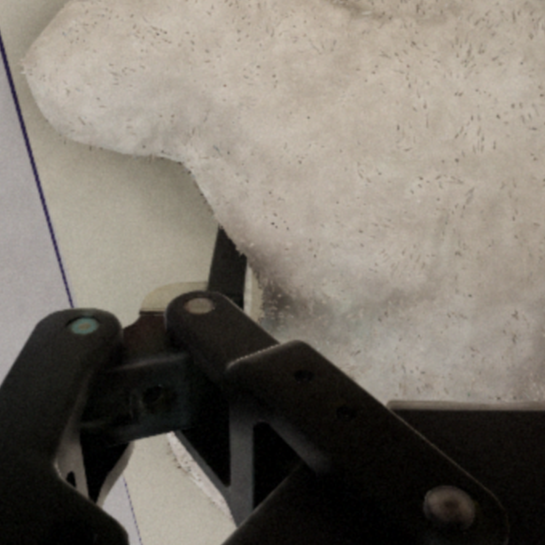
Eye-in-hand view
Estimate how far from the lens the spot at [119, 484] is.
Answer: 21.8 cm
How far from the camera would you say the spot at [226, 116] is?
Answer: 12.5 cm
Give me the depth of the spot at [258, 443].
Answer: 10.1 cm
Who's farther from the camera here, the spot at [71, 82] or the spot at [26, 327]?
Answer: the spot at [26, 327]
Distance of the spot at [440, 529] from the lens?
Answer: 7.2 cm
I'd like the distance from the camera to the spot at [231, 80].
Answer: 12.4 cm
I'd like to know the distance between the spot at [71, 82] and the spot at [119, 484].
Answer: 13.5 cm
